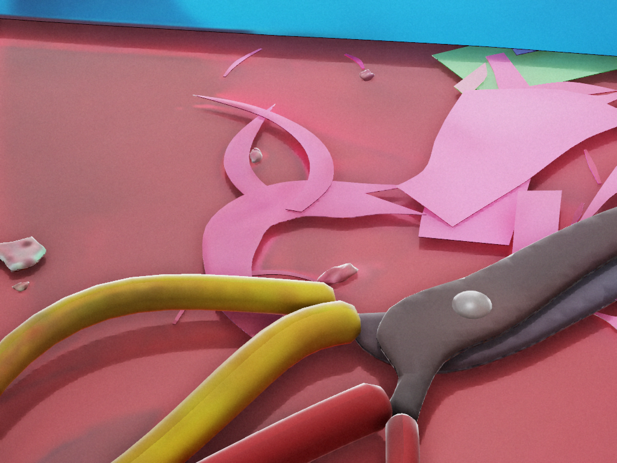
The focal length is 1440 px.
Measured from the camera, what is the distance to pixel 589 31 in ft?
1.35

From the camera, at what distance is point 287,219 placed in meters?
0.36

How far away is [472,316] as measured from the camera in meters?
0.32

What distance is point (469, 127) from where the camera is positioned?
1.257 feet

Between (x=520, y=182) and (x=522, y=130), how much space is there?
22mm

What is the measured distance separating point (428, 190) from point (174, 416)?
100 millimetres

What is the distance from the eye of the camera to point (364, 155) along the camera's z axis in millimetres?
380

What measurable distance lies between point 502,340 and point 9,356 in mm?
107

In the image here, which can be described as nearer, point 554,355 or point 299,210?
point 554,355

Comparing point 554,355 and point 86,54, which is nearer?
point 554,355

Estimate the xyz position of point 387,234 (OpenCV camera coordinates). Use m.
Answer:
(0.019, 0.001, 0.356)

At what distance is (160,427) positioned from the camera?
0.29 m

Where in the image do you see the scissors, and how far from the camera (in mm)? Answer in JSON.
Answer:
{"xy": [419, 325], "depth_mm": 317}

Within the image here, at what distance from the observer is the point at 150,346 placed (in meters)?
0.33

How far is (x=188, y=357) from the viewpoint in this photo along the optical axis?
32.4cm

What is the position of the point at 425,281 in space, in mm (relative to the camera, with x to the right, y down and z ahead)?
(28, 12, 343)

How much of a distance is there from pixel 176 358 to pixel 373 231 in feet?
0.21

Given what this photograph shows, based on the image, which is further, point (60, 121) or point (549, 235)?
point (60, 121)
